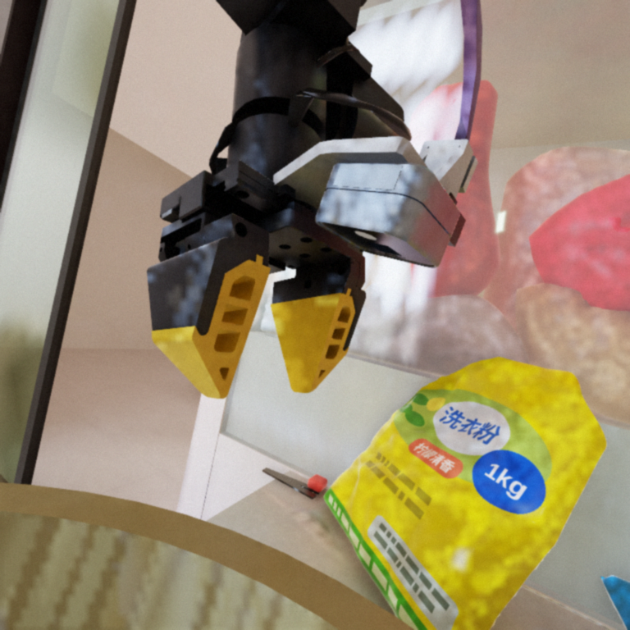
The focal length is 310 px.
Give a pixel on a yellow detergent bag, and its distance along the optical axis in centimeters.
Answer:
(427, 504), 20.8 centimeters

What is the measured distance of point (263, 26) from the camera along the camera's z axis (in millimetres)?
172

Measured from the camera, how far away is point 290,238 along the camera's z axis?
153mm

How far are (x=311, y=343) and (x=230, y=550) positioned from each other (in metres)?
0.110

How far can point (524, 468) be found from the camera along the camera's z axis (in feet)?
0.625

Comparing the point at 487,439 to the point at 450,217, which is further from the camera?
the point at 487,439

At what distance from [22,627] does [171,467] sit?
6.030 feet

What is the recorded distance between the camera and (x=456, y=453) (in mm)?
226

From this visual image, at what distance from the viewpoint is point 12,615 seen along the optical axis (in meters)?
0.082

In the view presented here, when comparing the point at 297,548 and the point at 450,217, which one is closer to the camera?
the point at 450,217

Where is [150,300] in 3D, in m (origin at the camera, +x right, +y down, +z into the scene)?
(-0.076, -0.007, 0.144)

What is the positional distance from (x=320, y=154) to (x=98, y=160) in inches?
47.04

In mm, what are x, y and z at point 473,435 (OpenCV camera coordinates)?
(115, 87, 226)

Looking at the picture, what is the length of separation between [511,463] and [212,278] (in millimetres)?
210

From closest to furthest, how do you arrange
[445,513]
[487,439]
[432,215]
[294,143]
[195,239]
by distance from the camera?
[432,215] < [195,239] < [294,143] < [445,513] < [487,439]

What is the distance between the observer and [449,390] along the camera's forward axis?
0.932 ft

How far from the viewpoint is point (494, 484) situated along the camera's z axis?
19.4 centimetres

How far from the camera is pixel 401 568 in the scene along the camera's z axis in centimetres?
19.3
